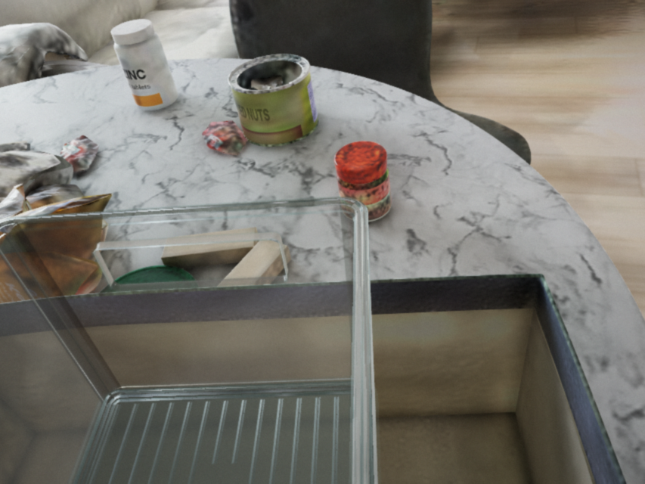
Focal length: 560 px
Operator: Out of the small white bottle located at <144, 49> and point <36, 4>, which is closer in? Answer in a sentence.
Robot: When the small white bottle located at <144, 49> and point <36, 4> are compared by distance to the camera, the closer is the small white bottle located at <144, 49>.
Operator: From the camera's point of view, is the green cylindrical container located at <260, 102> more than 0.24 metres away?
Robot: Yes
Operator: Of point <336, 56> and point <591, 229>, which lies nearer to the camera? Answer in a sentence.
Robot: Of point <336, 56> and point <591, 229>, the shallower in depth is point <336, 56>.
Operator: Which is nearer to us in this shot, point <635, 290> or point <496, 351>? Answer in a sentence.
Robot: In this photo, of point <635, 290> and point <496, 351>, the one closer to the camera is point <496, 351>.
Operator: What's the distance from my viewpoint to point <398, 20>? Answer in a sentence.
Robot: Seen from the camera, point <398, 20> lies at a depth of 1.189 metres.
